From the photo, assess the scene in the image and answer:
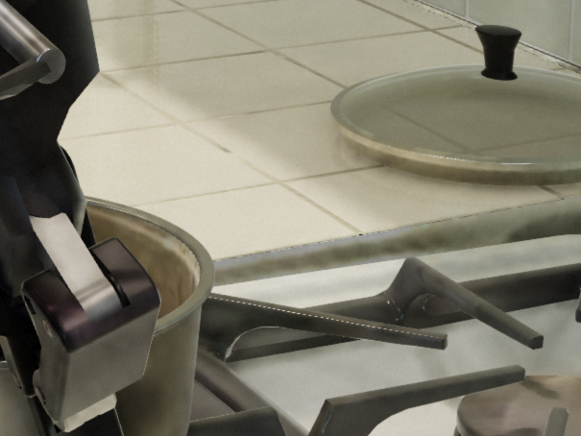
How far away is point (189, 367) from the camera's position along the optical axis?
24.55 inches

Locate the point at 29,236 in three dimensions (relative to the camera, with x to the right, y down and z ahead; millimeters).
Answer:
(-63, 5, 496)

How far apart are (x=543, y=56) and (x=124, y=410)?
0.658m

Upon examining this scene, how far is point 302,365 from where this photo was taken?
0.833m

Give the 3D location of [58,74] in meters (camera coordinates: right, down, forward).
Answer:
(-0.049, -0.030, 0.434)

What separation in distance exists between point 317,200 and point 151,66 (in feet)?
0.815

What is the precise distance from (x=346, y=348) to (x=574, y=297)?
116 mm

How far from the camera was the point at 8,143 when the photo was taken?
19.12 inches

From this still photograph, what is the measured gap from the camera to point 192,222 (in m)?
0.927

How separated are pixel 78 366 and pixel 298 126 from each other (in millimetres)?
576

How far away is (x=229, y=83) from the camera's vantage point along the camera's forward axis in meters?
1.143

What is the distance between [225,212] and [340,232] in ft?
0.190

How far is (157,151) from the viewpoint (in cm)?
102.5

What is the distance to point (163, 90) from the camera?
1.127 m

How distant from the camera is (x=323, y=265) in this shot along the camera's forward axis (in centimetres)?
91.1

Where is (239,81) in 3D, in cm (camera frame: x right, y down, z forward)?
(-2.9, -7.7, 114.7)

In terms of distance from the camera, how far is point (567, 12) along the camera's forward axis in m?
1.174
